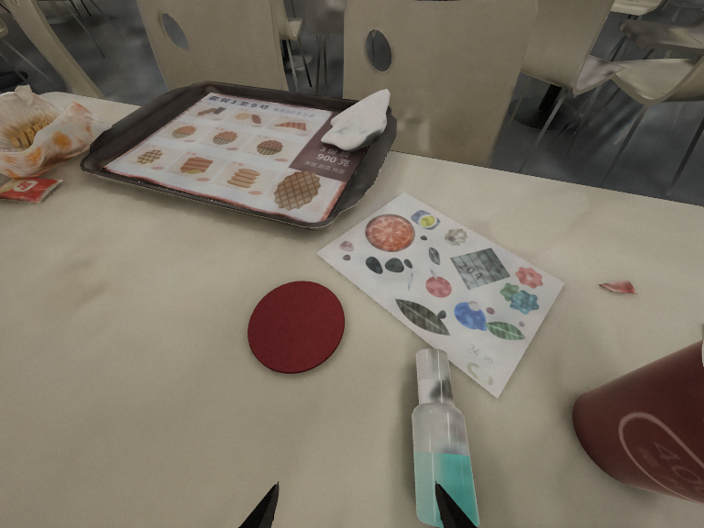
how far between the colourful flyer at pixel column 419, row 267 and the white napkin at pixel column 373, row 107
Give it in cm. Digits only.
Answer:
26.6
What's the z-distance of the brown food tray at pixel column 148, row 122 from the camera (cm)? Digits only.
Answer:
46.4
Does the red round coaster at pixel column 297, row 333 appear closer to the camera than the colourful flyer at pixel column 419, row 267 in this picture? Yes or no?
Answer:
yes
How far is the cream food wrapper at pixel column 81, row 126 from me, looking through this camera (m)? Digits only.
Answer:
0.409
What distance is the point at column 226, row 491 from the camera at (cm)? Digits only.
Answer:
19.3
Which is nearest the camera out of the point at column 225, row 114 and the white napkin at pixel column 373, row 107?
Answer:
white napkin at pixel column 373, row 107
